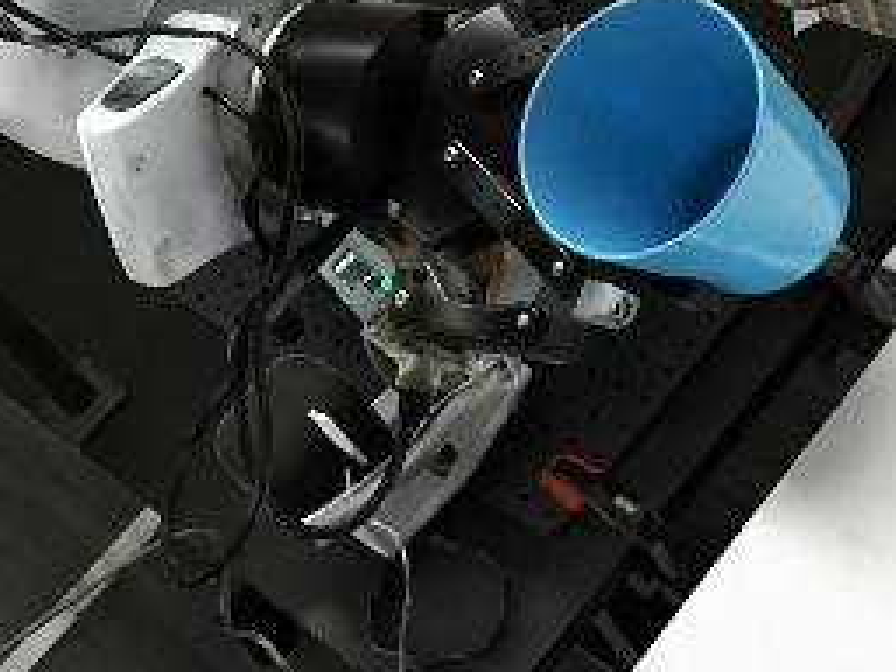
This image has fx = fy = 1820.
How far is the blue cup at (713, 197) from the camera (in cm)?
54.7
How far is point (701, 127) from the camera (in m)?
0.567
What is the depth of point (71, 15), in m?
0.662
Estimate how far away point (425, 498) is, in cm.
122.6
